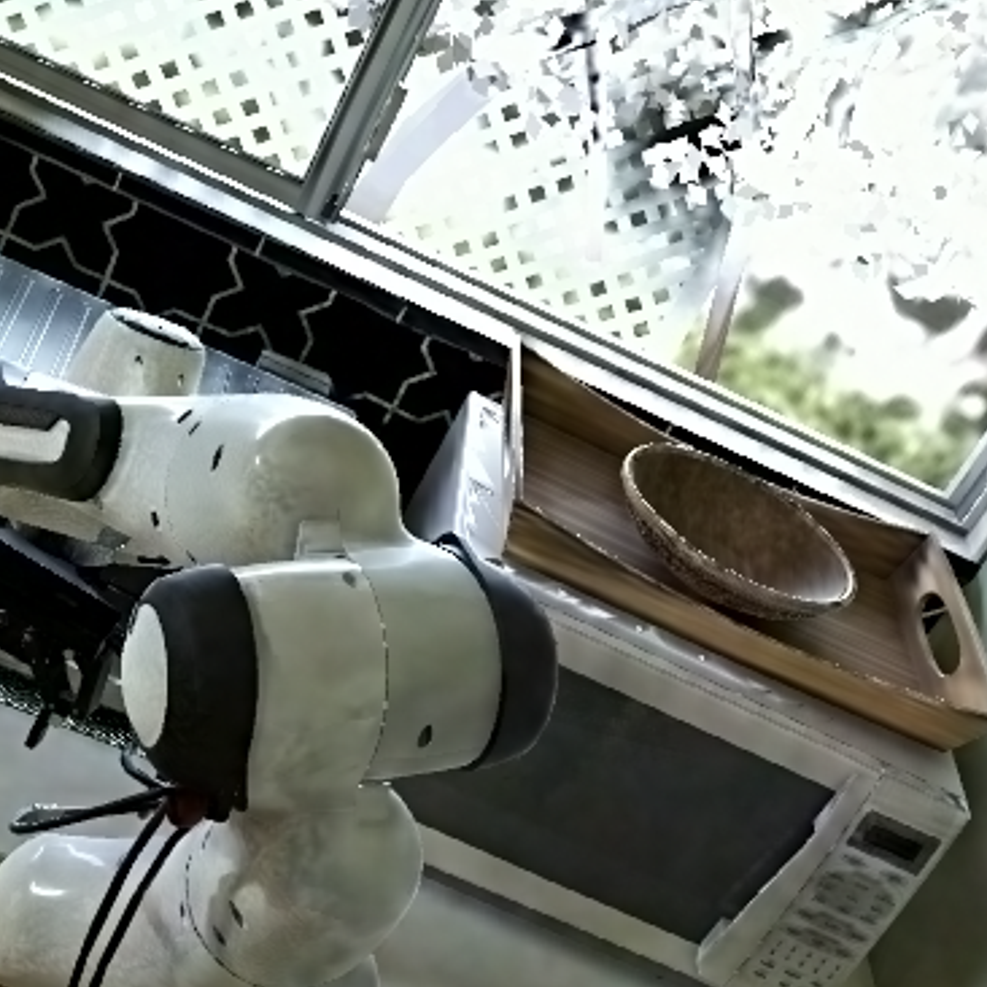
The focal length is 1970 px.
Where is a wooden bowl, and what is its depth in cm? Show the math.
Pixel: (742, 529)
Opposite edges: (623, 464), (839, 609)
Size in the image = sqrt((839 - 623)^2 + (609 - 464)^2) = 260 px
Actual size ≈ 23.8 cm
Depth = focal length * actual size / size in the image = 1970 * 23.8 / 260 = 180.3 cm
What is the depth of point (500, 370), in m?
2.068
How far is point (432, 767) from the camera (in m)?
0.977
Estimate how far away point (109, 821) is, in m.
1.692
